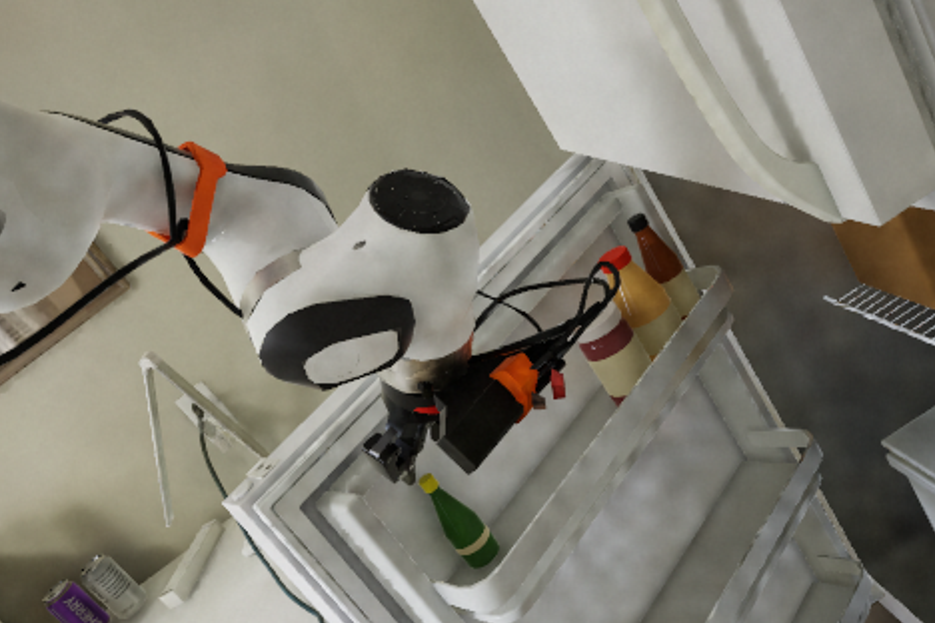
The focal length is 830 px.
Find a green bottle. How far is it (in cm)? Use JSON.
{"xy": [472, 540], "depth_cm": 92.8}
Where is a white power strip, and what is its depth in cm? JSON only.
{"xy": [186, 578], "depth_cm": 151.8}
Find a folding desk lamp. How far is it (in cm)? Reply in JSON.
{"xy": [260, 452], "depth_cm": 145.2}
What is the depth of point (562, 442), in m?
1.06
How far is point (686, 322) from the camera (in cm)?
100.6
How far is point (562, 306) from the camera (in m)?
1.10
